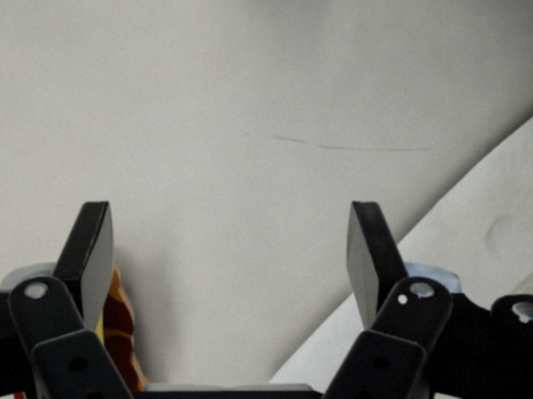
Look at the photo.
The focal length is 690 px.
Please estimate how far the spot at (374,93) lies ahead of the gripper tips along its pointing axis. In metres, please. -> approx. 0.12 m
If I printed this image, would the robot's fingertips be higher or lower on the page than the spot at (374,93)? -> lower
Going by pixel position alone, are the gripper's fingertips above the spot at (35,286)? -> yes
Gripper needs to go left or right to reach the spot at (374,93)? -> right
